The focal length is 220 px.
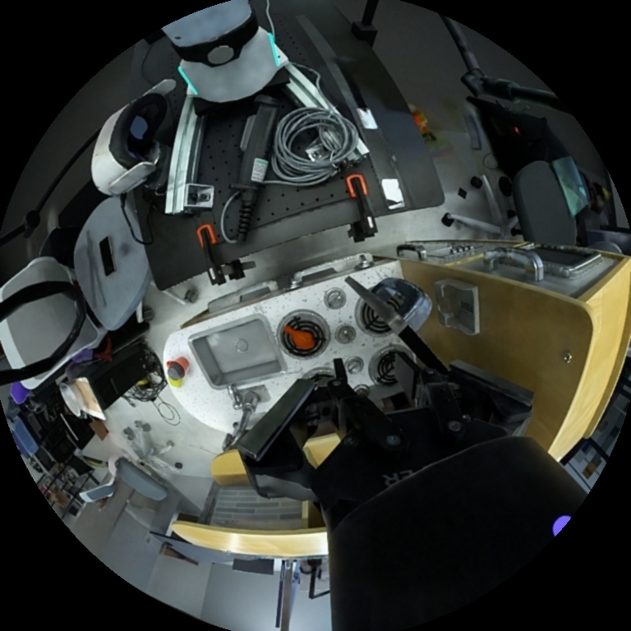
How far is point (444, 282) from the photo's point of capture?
0.299 m

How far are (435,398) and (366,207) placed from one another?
11.71 inches

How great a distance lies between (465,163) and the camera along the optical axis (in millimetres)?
883

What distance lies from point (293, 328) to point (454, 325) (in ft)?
1.198

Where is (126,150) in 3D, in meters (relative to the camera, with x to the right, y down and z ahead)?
(-0.262, -0.229, 0.172)

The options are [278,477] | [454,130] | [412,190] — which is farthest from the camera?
[454,130]

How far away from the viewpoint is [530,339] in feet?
0.525

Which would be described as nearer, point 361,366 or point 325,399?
point 325,399

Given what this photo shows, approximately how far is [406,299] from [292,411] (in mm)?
126

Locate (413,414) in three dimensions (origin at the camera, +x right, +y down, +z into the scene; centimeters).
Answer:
(4.4, 4.4, 8.7)

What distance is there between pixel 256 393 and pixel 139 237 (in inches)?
26.24

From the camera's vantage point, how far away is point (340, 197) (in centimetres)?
32.9

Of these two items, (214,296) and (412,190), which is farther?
(214,296)

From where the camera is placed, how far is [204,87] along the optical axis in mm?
191

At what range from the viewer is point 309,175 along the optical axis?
0.295 meters

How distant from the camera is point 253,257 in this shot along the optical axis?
104.0 cm

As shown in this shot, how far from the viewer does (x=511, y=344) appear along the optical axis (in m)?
0.194
